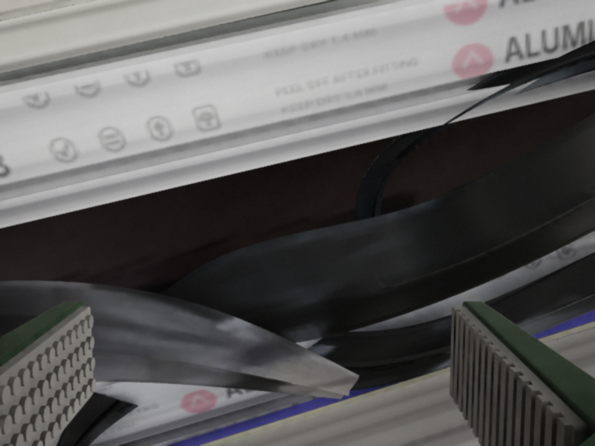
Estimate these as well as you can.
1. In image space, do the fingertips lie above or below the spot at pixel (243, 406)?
Above
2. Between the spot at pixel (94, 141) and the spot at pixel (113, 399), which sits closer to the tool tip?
The spot at pixel (94, 141)
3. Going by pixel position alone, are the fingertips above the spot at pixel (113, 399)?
Yes
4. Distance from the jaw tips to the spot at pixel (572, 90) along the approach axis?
5.1 inches
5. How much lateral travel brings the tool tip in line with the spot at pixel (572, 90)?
5.0 inches to the right
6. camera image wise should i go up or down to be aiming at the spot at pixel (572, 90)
Up
